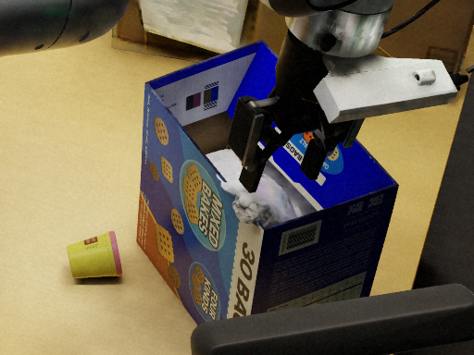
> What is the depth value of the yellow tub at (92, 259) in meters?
Maybe 1.56 meters.
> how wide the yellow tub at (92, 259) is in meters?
The yellow tub at (92, 259): about 0.05 meters.
